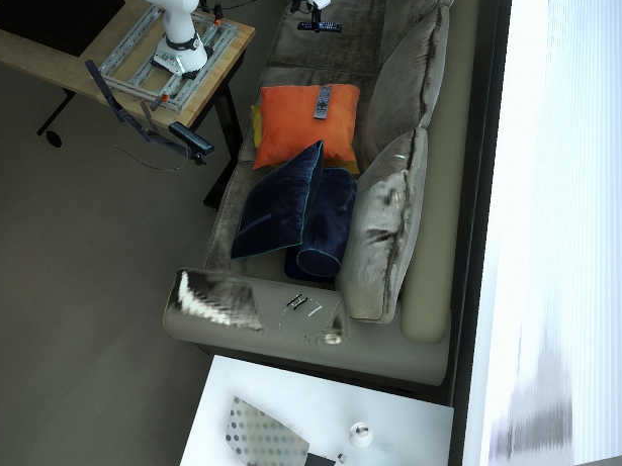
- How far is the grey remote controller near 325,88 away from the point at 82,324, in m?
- About 1.59m.
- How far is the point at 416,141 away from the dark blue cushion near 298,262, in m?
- About 0.58m.
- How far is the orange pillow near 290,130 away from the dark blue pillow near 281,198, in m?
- About 0.40m.
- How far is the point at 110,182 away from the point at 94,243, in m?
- About 0.37m.
